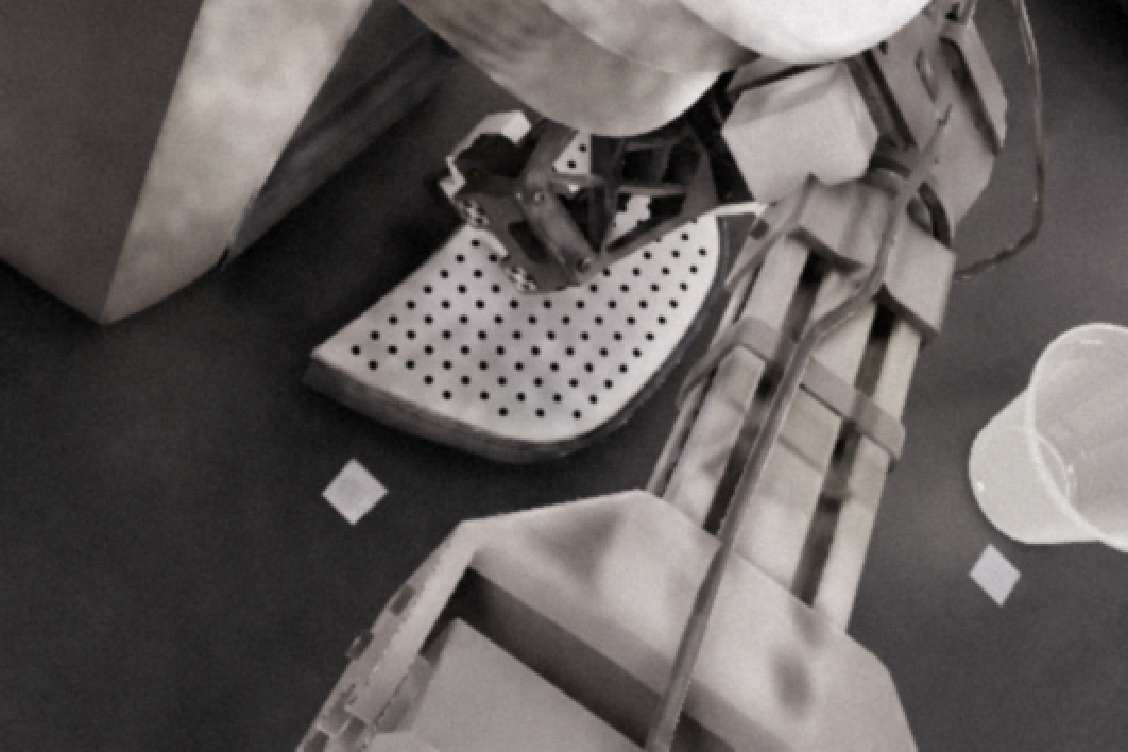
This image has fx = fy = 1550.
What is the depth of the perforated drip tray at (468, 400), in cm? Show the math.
True size ≈ 13.8 cm
Edges: (331, 335), (687, 329)
Size in pixels = √((687 − 331)² + (335 − 329)²) = 356 px
Distance from the camera = focal length × true size / size in pixels = 1550 × 13.8 / 356 = 60.1 cm
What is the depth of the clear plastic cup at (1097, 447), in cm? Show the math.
True size ≈ 8.9 cm
Edges: (1088, 541), (1109, 325)
Size in pixels = √((1109 − 1088)² + (541 − 325)²) = 217 px
Distance from the camera = focal length × true size / size in pixels = 1550 × 8.9 / 217 = 63.6 cm
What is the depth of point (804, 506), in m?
0.29
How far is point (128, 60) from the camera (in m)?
0.36
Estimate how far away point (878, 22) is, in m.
0.35
